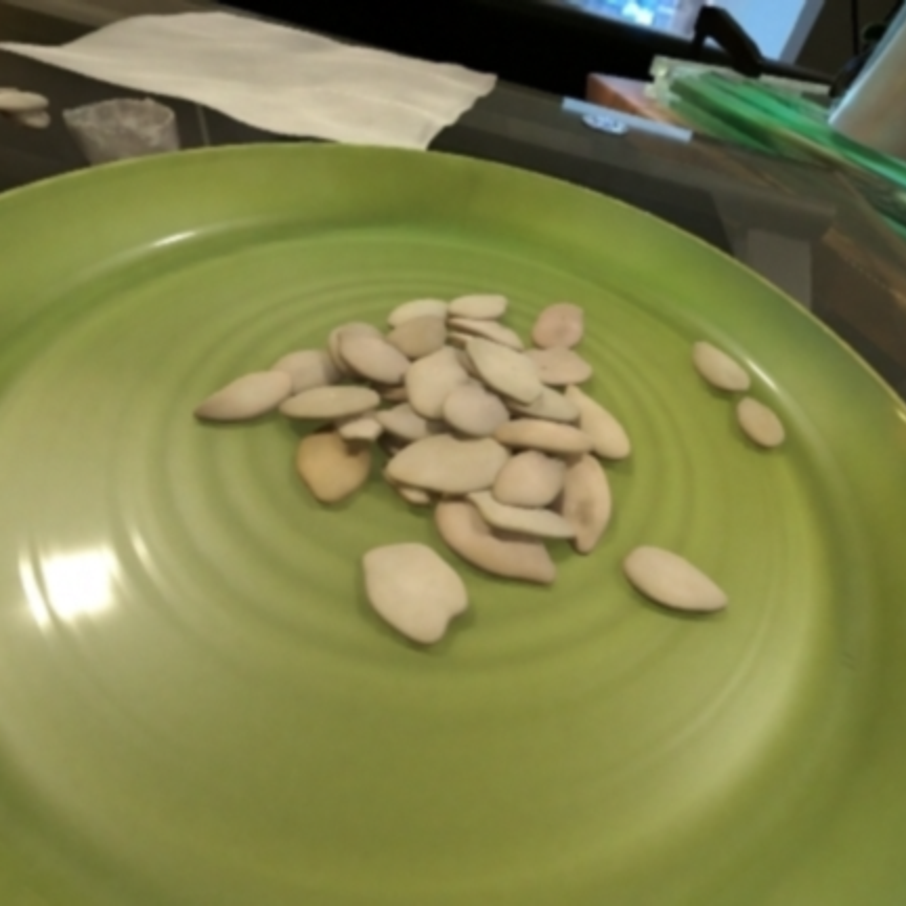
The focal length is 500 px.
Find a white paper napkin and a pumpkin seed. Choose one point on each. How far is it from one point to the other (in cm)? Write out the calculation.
White paper napkin: at (244, 68), depth ≈ 23.2 cm
Pumpkin seed: at (397, 590), depth ≈ 7.2 cm
Difference in the image plane ≈ 22.4 cm
Depth difference = 23.2 - 7.2 = 16.0 cm
Distance = sqrt(difference in the image plane^2 + depth difference^2) = sqrt(22.4^2 + 16.0^2) = 27.5 cm
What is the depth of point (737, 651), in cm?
7.9
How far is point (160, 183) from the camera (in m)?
0.12
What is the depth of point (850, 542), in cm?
9.7
